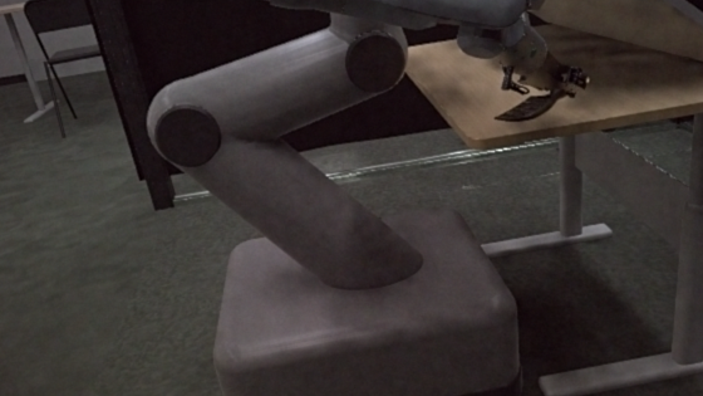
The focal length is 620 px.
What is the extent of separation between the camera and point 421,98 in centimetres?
247.9

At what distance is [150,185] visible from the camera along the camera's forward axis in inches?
96.24

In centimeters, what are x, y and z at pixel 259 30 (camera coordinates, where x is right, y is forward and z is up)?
(-34.7, 233.8, 62.9)

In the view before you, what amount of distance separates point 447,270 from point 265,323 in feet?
1.22

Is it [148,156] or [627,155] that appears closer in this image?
[627,155]

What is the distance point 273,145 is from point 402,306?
1.245ft

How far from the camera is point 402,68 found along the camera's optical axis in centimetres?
106.2

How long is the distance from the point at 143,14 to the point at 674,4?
1.87 meters

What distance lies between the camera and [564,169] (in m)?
1.69

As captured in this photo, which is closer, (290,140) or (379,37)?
(379,37)

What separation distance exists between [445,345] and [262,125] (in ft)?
1.66

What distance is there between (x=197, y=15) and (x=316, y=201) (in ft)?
4.64

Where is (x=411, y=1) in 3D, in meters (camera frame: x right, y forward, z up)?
(0.064, 0.660, 0.209)

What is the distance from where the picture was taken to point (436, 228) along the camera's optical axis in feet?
4.59

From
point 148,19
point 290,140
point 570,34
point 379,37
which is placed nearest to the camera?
point 379,37

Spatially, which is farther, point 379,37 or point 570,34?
point 570,34

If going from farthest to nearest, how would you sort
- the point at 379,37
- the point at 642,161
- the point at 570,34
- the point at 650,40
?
the point at 570,34 → the point at 642,161 → the point at 650,40 → the point at 379,37

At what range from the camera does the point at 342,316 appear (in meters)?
1.14

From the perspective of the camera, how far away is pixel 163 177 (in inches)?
95.99

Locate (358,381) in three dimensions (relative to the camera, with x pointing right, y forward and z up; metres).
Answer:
(0.013, 1.116, -0.332)

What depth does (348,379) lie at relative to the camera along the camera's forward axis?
1.11 meters

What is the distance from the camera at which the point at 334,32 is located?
107.2 cm

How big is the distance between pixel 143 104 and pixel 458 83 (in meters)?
1.48
